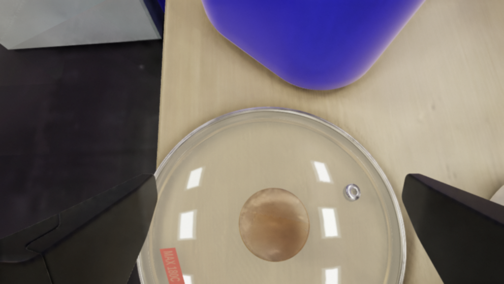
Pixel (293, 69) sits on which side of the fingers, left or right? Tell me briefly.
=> From what I can see, right.
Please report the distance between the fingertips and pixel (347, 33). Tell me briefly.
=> Around 9.6 cm, I'd say.
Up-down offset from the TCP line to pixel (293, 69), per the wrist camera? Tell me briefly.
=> A correction of 2.1 cm up.
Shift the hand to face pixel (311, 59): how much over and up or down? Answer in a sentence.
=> Translate 2.5 cm to the right and 3.0 cm up.
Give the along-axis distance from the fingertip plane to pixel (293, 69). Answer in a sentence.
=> That'd be 11.9 cm.
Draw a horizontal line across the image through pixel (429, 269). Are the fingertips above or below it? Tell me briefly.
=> In the image, the fingertips are above pixel (429, 269).
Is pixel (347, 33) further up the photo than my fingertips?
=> Yes.
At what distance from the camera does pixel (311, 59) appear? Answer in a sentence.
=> It's about 19.1 cm away.
